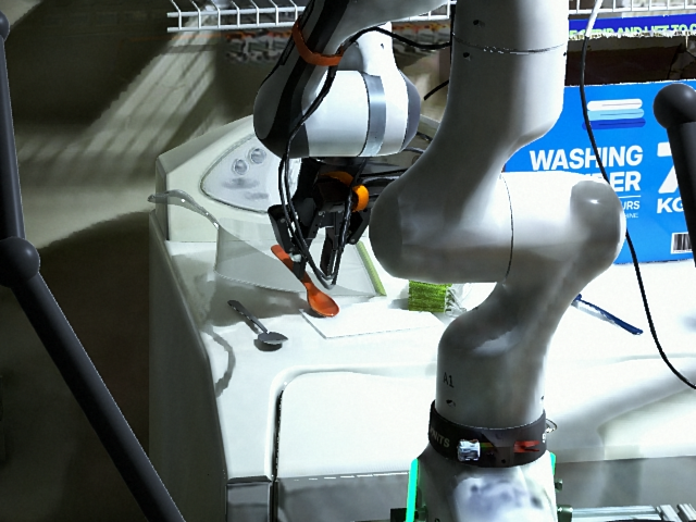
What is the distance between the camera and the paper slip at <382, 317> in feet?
9.1 ft
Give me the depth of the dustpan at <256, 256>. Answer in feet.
9.4 ft
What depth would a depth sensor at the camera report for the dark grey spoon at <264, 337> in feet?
8.8 ft
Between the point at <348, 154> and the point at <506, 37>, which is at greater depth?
The point at <348, 154>
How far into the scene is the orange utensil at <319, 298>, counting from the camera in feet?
9.1 ft
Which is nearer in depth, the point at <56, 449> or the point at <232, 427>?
The point at <232, 427>
